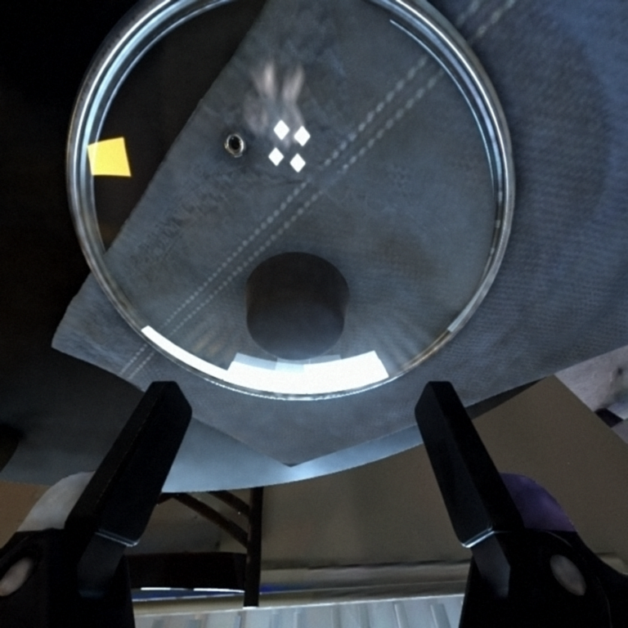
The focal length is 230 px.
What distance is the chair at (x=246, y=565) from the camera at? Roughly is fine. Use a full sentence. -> The camera is separated from the chair at (x=246, y=565) by 44 cm.
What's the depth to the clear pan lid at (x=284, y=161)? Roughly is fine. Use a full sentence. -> By my estimate, the clear pan lid at (x=284, y=161) is 11 cm from the camera.
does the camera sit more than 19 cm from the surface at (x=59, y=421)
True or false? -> true
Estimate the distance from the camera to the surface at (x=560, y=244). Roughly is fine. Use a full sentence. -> The depth of the surface at (x=560, y=244) is 15 cm.
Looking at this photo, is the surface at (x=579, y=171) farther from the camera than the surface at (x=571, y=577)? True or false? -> true
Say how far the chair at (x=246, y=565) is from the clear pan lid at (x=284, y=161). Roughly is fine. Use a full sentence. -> Measured in 3D, the distance from the chair at (x=246, y=565) to the clear pan lid at (x=284, y=161) is 65 cm.
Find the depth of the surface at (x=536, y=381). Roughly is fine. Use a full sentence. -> From the lens, the surface at (x=536, y=381) is about 26 cm away.
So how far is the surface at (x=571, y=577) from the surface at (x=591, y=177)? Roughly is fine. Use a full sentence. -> The surface at (x=571, y=577) and the surface at (x=591, y=177) are 19 cm apart.
